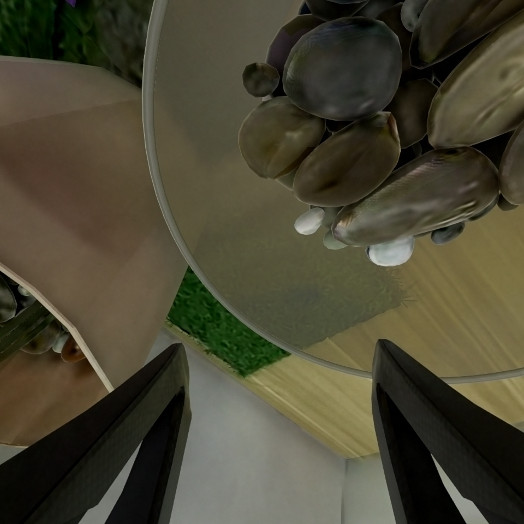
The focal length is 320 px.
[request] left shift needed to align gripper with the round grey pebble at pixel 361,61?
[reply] nope
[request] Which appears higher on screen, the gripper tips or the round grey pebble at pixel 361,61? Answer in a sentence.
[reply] In the 2D image, the round grey pebble at pixel 361,61 appears higher than the gripper tips.
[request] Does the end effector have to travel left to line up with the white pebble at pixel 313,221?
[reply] nope
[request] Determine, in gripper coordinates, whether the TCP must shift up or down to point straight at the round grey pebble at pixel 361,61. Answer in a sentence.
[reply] To aim directly at the round grey pebble at pixel 361,61, the end effector must shift, in its own frame, up.
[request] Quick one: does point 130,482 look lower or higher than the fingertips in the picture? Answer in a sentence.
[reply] Point 130,482 is lower in the picture.
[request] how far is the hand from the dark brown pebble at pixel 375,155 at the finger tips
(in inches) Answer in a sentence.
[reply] From the fingertips, the distance to the dark brown pebble at pixel 375,155 comes to 3.3 in.
